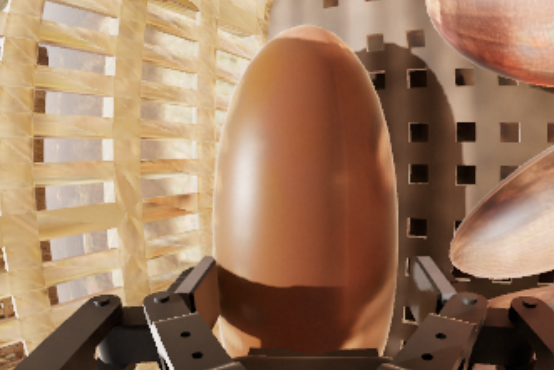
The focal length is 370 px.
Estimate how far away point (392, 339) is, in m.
0.168
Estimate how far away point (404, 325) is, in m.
0.165
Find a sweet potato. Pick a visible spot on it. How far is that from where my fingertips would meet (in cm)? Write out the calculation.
Where the fingertips would meet: at (316, 277), depth ≈ 14.9 cm
Sweet potato: at (280, 258), depth ≈ 12.1 cm
Ahead = object depth − fingertip depth = 12.1 − 14.9 = -2.8 cm
Right of the fingertips ≈ -1.2 cm
Down from the fingertips ≈ -1.3 cm
Straight-line distance = √(ahead² + right² + down²) = √((-2.8)² + (-1.2)² + (-1.3)²) = 3.3 cm
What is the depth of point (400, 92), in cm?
15.8
